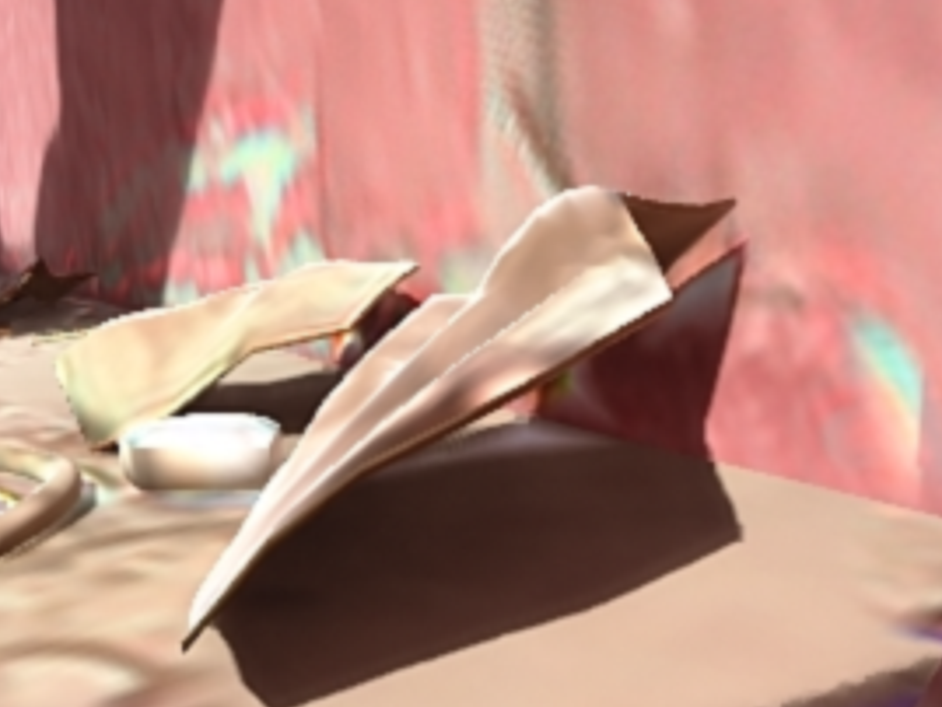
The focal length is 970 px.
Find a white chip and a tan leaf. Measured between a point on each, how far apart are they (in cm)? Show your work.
White chip: pixel (190, 442), depth ≈ 10.4 cm
Tan leaf: pixel (309, 306), depth ≈ 11.8 cm
Difference across the image ≈ 2.0 cm
Depth difference = 11.8 − 10.4 = 1.4 cm
Total distance = √(difference across the image² + depth difference²) = √(2.0² + 1.4²) = 2.4 cm
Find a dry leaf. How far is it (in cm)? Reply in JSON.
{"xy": [502, 351], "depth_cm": 5.9}
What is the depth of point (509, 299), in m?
0.074
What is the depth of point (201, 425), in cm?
10.6
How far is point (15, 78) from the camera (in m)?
0.327
